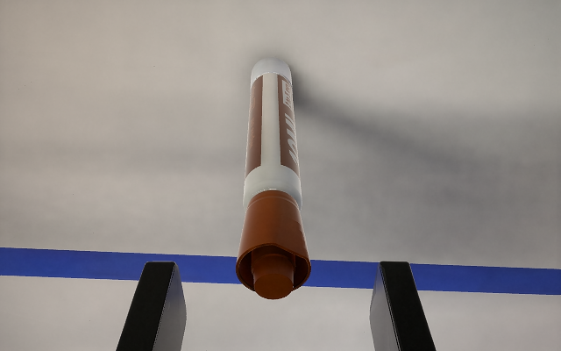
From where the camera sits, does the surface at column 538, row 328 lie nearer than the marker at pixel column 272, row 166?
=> No.
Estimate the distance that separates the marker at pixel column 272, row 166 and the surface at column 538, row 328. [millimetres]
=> Just about 282mm.
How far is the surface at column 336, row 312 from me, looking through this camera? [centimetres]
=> Its depth is about 30.8cm.
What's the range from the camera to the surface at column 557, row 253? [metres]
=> That's 0.279m.
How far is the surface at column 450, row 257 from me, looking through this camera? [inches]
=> Estimated at 11.0in.
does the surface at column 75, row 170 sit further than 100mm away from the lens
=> Yes.
